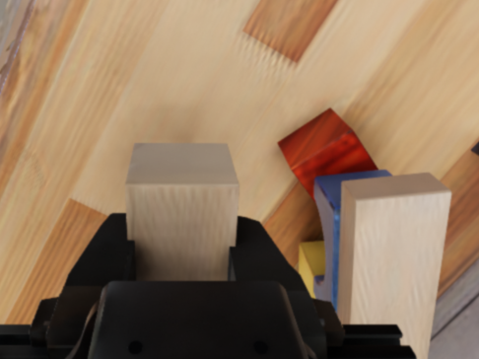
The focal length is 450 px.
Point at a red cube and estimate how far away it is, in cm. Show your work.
Pixel: (321, 148)
Edges: (296, 176), (357, 136)
Size in the image = √((357 - 296)² + (176 - 136)²) = 73 px
True size ≈ 2.8 cm
Depth = focal length · true size / size in the image = 450 · 2.8 / 73 = 17.3 cm
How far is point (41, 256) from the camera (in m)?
0.24
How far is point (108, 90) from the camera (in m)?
0.20
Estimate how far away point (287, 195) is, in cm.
22.2
